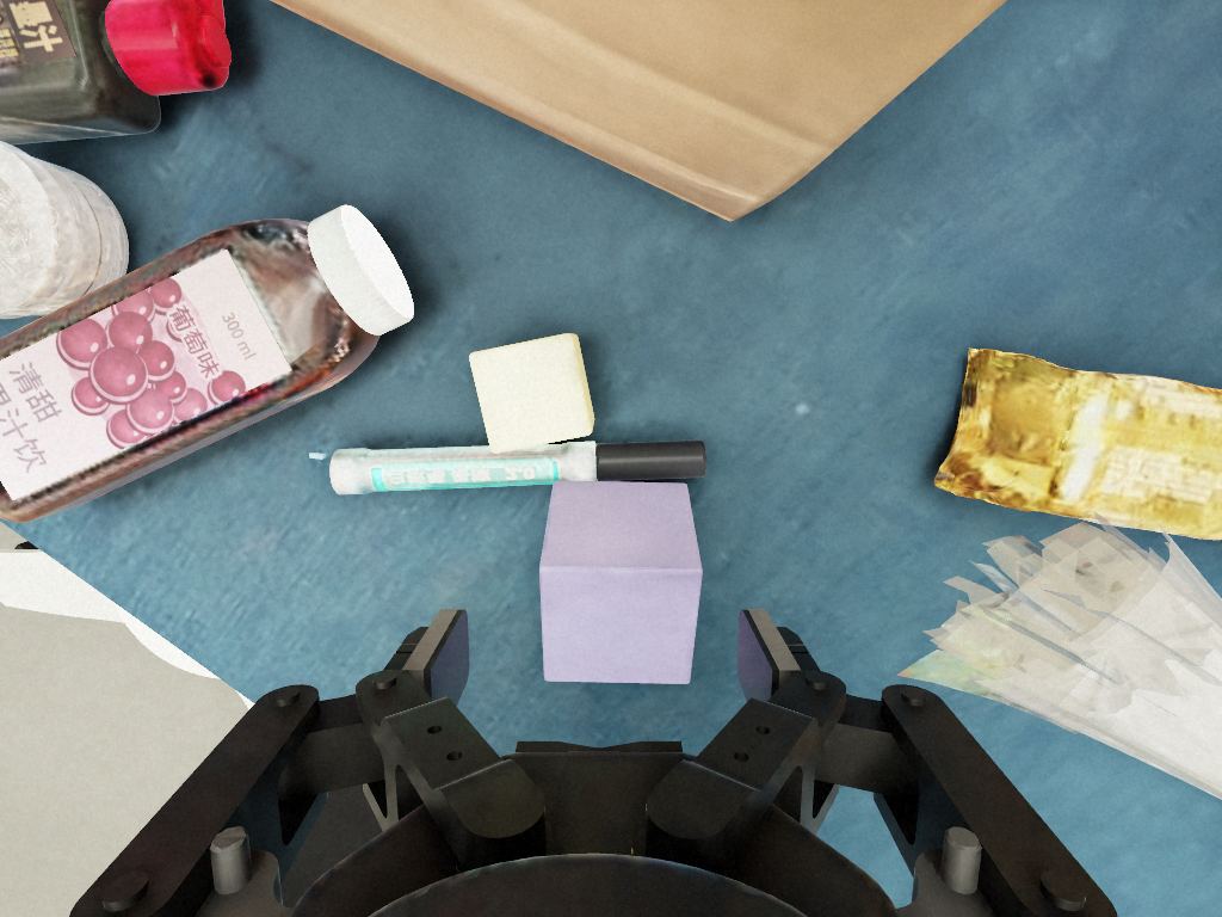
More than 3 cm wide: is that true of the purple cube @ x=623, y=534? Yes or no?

yes

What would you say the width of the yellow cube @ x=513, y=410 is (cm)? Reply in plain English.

Approximately 3.8 cm.

